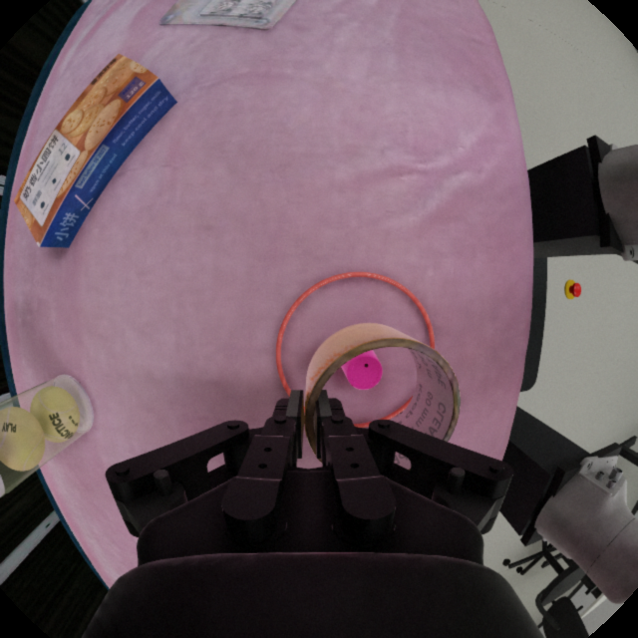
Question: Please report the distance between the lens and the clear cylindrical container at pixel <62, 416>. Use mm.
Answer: about 200 mm

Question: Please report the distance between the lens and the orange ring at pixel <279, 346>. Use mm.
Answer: about 246 mm

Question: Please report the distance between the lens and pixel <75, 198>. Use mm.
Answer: about 193 mm

